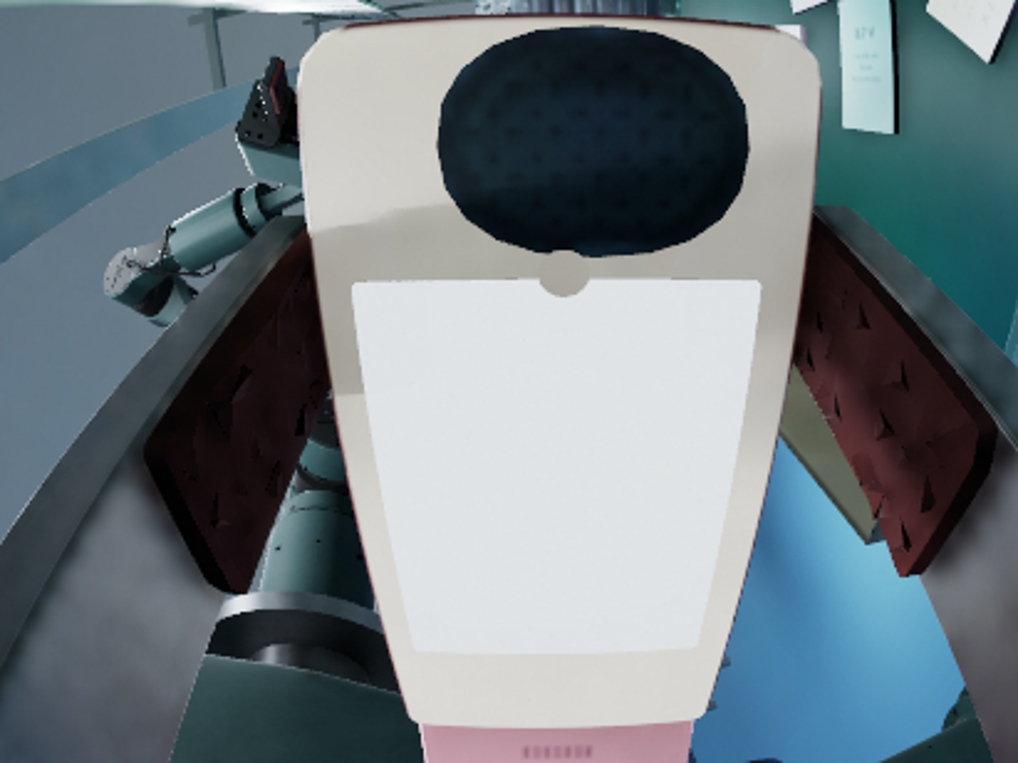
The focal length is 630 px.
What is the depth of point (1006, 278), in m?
0.228
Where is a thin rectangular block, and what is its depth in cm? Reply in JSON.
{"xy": [863, 43], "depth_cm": 28.9}
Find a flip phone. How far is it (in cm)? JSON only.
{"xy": [575, 201], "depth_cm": 6.0}
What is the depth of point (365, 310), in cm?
6.4
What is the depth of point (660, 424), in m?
0.070
